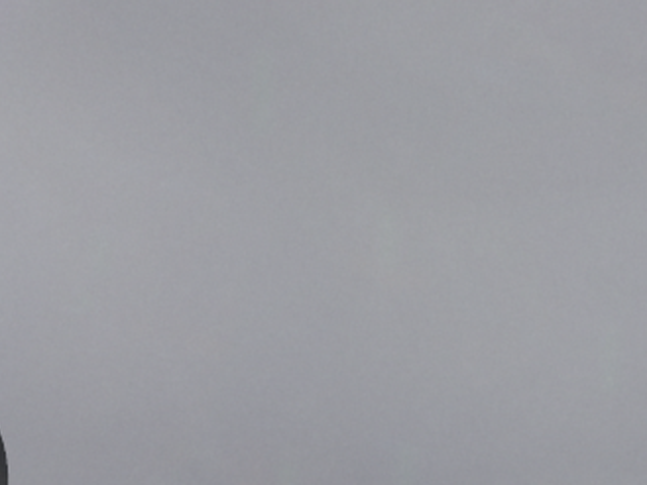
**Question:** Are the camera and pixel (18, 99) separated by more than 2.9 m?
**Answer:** No

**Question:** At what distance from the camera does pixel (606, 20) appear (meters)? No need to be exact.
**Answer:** About 1.6 m

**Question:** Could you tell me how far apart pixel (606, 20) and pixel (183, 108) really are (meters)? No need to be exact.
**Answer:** About 0.4 m

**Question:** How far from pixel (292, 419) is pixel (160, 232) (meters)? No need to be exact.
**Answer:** About 0.2 m

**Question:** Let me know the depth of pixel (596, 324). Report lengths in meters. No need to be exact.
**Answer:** About 1.5 m

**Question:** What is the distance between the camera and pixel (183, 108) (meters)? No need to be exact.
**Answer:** About 1.5 m

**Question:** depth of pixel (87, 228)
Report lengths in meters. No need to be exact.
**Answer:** About 1.4 m

